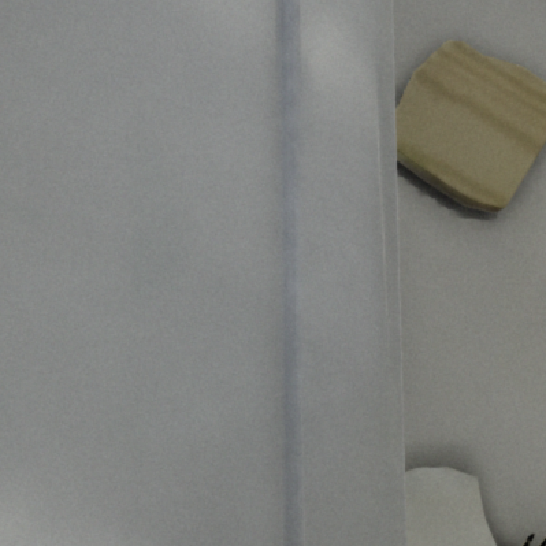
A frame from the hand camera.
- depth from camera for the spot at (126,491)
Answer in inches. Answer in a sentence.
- The distance between the lens and the spot at (126,491) is 3.7 inches.
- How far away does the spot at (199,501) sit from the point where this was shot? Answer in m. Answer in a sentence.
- From where the picture was taken, the spot at (199,501) is about 0.093 meters away.
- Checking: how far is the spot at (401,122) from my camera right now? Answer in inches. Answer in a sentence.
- The distance between the lens and the spot at (401,122) is 8.6 inches.
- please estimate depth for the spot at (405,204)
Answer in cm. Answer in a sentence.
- The spot at (405,204) lies at roughly 22.2 centimeters from the camera.
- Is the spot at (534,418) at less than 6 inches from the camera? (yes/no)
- No
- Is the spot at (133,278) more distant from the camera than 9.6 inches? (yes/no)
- No
